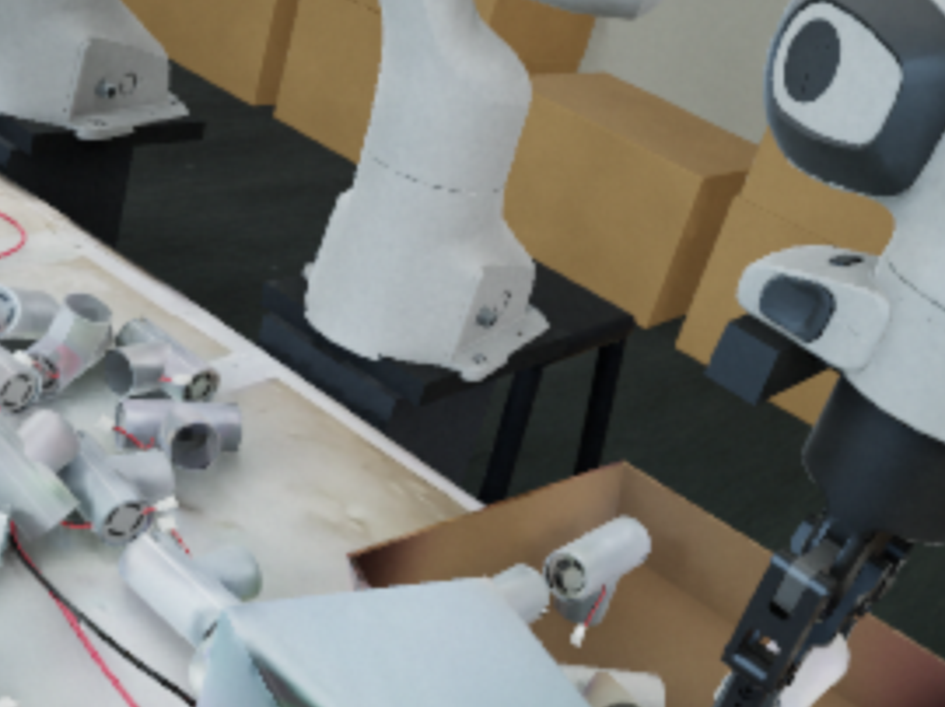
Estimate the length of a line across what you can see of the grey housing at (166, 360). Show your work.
True span ≈ 6.7 cm
Edges: (105, 356), (206, 363)
Span in pixels = √((206 - 105)² + (363 - 356)²) = 101 px
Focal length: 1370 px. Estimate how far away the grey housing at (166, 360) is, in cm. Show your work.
Distance = focal length · true span / span in pixels = 1370 · 6.7 / 101 = 90.9 cm
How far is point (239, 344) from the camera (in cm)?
101.8
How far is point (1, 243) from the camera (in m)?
1.041
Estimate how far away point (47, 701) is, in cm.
65.2
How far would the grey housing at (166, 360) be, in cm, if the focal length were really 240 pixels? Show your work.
Distance = focal length · true span / span in pixels = 240 · 6.7 / 101 = 15.9 cm
